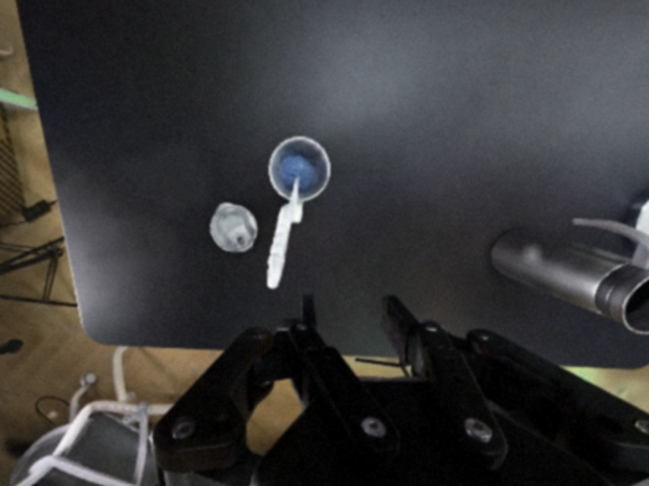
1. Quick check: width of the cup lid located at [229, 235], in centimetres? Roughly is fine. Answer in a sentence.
The cup lid located at [229, 235] has a width of 9 centimetres.
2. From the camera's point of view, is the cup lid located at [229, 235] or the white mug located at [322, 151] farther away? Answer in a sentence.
Out of the white mug located at [322, 151] and the cup lid located at [229, 235], the one further from the camera is the cup lid.
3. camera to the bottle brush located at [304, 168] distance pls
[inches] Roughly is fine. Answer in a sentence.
In this image, the depth of the bottle brush located at [304, 168] is roughly 16 inches.
